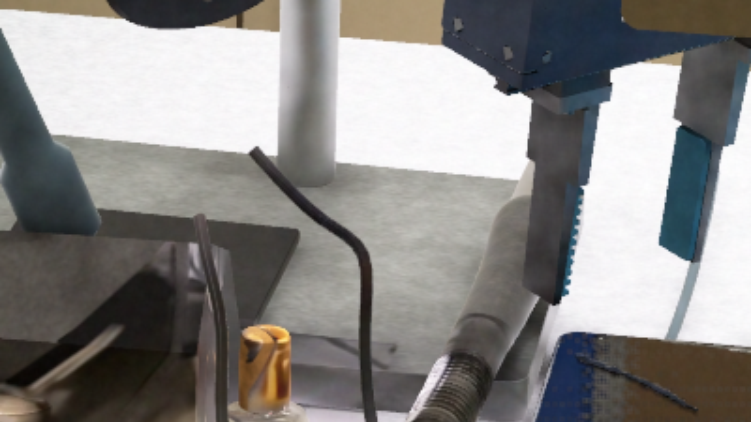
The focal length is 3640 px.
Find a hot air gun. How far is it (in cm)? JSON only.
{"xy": [442, 407], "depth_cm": 122.7}
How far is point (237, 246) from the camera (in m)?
1.40
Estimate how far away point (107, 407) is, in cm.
120.7
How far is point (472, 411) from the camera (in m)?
1.24
